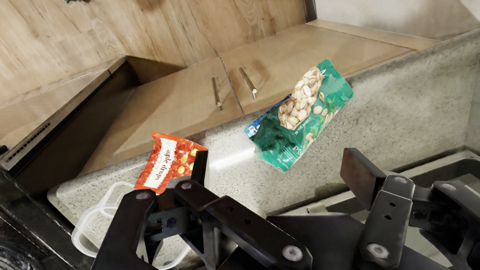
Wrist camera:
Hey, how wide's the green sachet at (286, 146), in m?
0.082 m
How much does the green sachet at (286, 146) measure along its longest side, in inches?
7.6 in
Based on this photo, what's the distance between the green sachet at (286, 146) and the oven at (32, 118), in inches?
24.2 in
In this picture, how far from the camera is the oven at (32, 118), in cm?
60.3 cm
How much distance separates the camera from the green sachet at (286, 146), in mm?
412 mm
